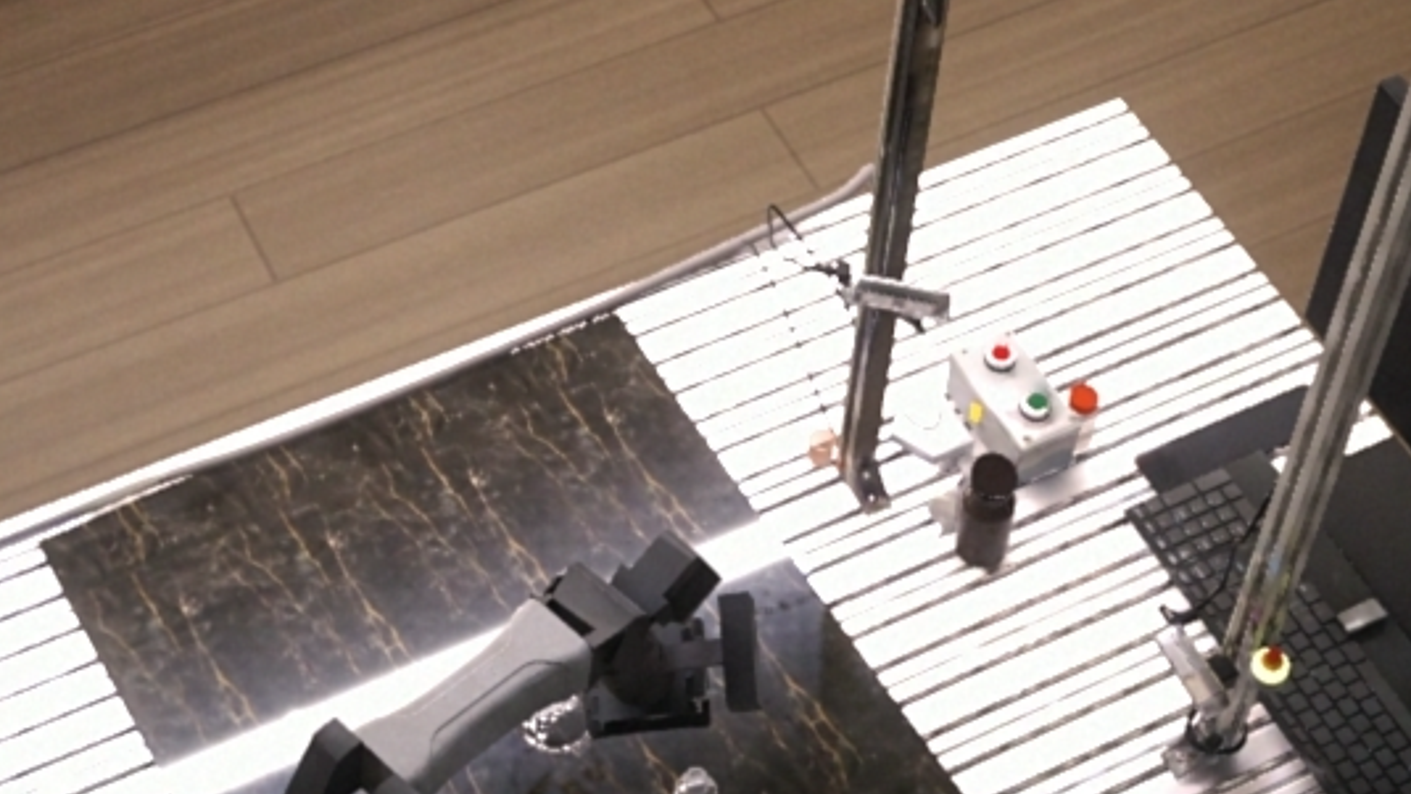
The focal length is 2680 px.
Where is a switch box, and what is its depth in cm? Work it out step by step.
Location: (1006, 399)
Edges: (965, 343), (1057, 469)
Size in the image = sqrt((1057 - 965)^2 + (469 - 343)^2) = 156 px
True size: about 15.0 cm
Distance = focal length * true size / size in the image = 2680 * 15.0 / 156 = 257.7 cm
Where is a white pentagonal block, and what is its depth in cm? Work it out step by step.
Location: (937, 441)
Edges: (903, 395), (945, 461)
Size in the image = sqrt((945 - 903)^2 + (461 - 395)^2) = 78 px
True size: about 8.0 cm
Distance = focal length * true size / size in the image = 2680 * 8.0 / 78 = 274.9 cm
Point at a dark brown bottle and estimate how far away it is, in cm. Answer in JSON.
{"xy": [982, 544], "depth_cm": 247.8}
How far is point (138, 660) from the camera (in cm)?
243.8
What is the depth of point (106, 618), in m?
2.465
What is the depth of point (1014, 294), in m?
2.729
